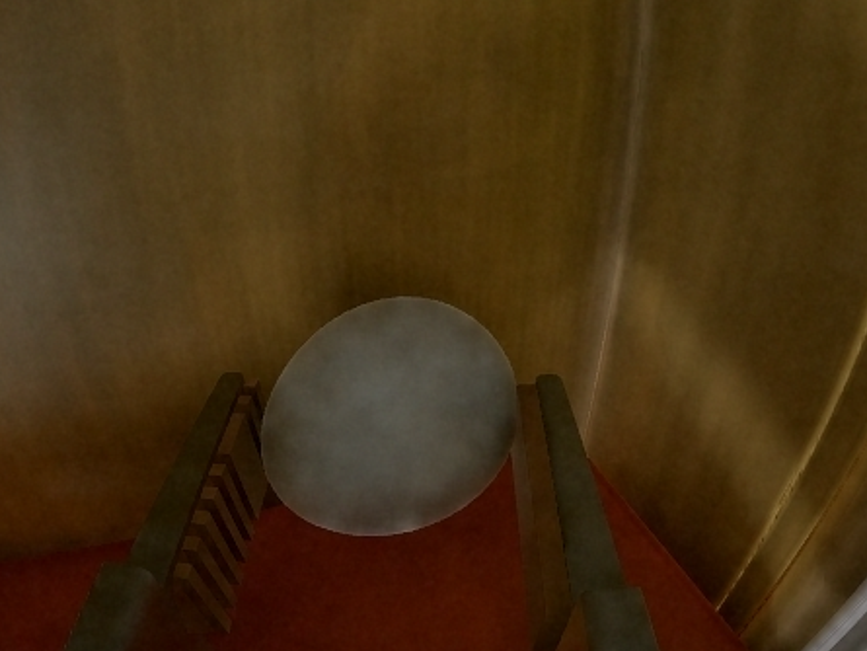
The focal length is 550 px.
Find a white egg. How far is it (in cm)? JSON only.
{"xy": [398, 441], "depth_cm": 7.1}
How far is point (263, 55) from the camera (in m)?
0.08
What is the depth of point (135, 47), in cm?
7.1
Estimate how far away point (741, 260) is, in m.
0.09
